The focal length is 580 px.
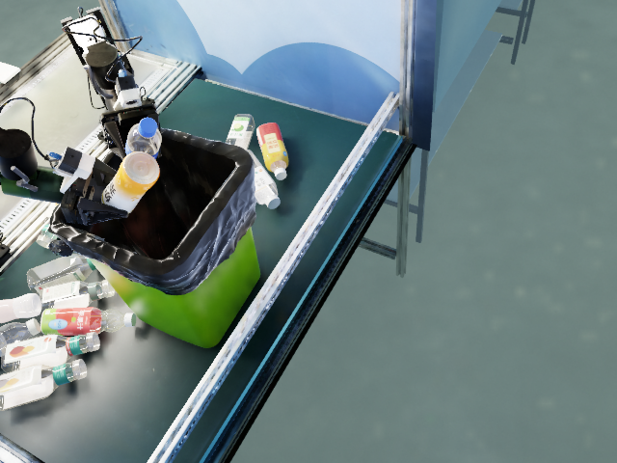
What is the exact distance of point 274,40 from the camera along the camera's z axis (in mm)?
1659

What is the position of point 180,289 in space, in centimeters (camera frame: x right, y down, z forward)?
(-22.7, 10.4, 103.1)

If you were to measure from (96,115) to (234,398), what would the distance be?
1061 millimetres

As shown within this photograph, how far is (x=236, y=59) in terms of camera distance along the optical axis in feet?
5.886

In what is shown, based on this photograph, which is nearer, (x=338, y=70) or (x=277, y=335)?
(x=277, y=335)

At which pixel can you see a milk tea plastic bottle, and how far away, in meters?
(137,177), 0.898 meters

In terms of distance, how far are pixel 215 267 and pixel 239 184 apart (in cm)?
17.1

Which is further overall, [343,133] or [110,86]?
[343,133]

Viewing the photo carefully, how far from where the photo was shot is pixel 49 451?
116.4cm

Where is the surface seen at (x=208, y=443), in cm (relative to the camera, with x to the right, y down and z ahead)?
(-19.6, 41.6, 114.1)

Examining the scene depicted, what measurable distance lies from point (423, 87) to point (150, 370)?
0.972m

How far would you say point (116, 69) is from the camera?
108.1cm

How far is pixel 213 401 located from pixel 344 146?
0.775 m

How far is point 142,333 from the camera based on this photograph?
4.295ft

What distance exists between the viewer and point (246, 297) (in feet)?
4.350

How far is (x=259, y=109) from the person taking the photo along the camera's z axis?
173.7 cm

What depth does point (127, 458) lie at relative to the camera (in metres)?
1.139

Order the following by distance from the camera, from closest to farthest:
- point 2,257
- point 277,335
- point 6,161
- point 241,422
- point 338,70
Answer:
point 6,161
point 241,422
point 277,335
point 2,257
point 338,70

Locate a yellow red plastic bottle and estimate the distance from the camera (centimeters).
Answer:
(266, 137), 156.4 centimeters
